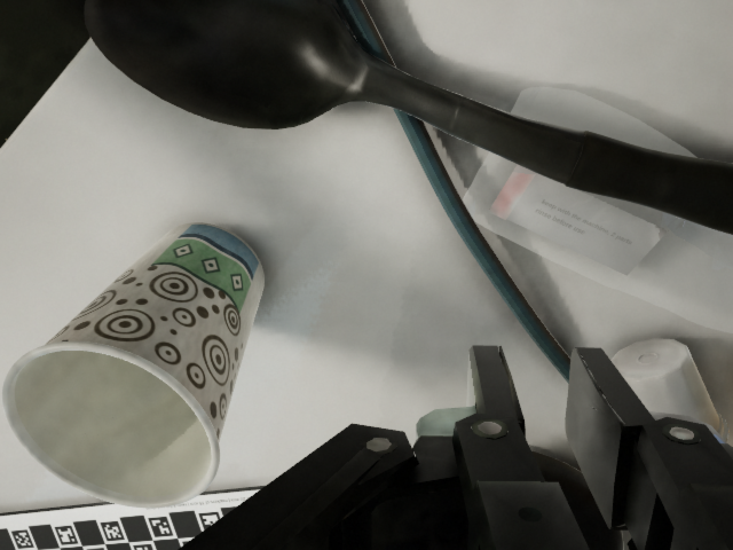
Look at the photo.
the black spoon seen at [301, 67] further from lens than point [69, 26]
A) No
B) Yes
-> A
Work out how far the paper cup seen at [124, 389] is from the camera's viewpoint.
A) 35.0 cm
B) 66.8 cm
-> A
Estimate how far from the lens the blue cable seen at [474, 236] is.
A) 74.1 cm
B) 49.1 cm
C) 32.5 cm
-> C
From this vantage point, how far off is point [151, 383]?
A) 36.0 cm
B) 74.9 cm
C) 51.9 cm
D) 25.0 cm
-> A
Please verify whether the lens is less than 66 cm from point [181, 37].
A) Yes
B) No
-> A
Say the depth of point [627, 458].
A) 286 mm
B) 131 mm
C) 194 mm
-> B
